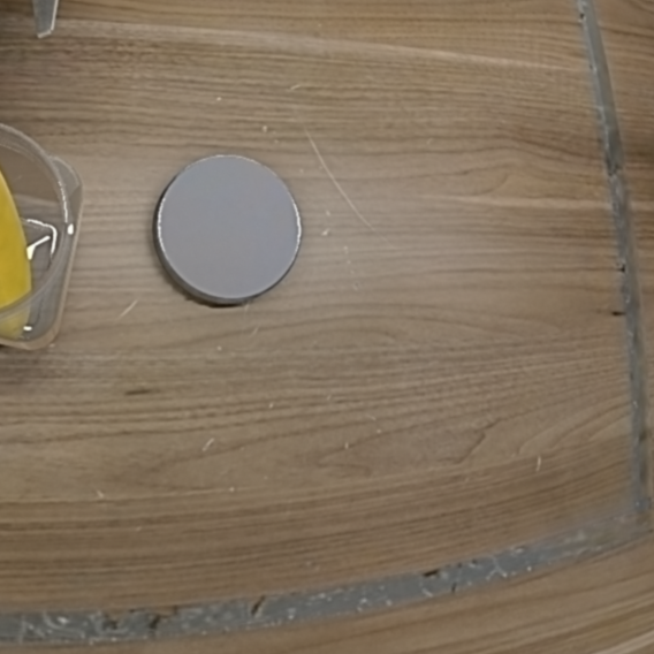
Depth-wise, the spot at <108, 154> or the spot at <603, 345>: which comes first? Answer: spot at <108, 154>
how far is it the spot at <529, 198> to the spot at <108, 154>
[millimetres] Answer: 288
What's the distance from my viewpoint to the spot at <211, 318>, in millimetres? Answer: 413
Give the depth of the spot at <529, 198> relative to the camera. [millimetres] Answer: 498
